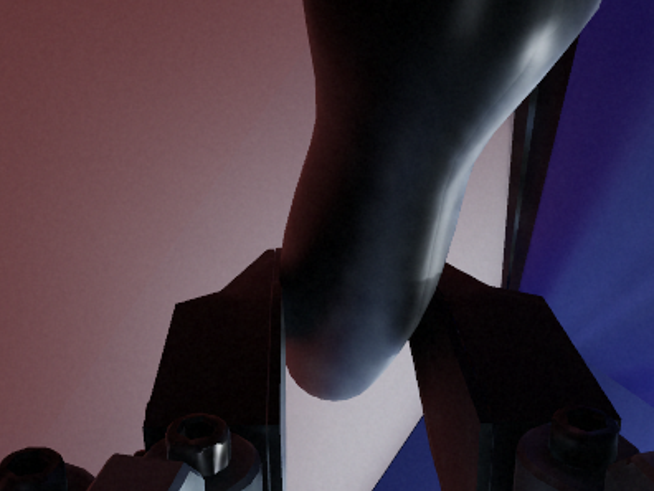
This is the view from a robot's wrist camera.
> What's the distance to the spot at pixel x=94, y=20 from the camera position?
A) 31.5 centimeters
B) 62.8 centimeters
B)
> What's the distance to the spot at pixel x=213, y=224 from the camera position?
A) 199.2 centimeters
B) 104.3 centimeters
B)
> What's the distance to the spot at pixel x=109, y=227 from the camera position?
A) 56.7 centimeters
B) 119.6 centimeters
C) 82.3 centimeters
C)
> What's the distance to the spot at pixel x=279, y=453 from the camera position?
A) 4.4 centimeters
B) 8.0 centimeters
B)
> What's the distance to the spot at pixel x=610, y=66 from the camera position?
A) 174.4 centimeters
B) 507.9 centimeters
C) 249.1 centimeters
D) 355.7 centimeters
A)
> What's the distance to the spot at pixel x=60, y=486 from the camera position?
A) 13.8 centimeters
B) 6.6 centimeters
B)
